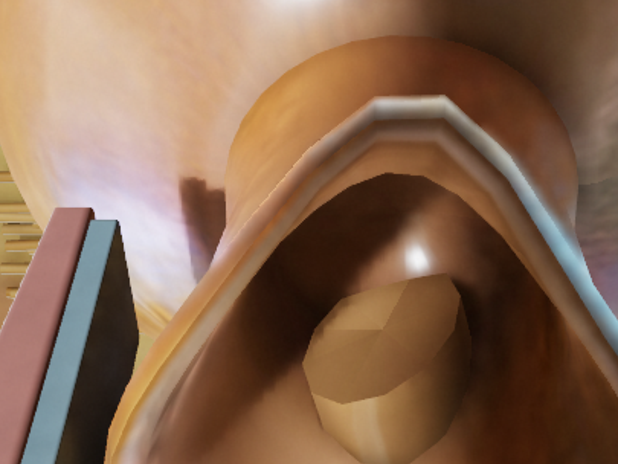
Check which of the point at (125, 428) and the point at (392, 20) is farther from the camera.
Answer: The point at (392, 20) is farther.
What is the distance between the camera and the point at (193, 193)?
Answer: Around 162 millimeters.
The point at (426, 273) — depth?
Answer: Looks like 158 millimeters.
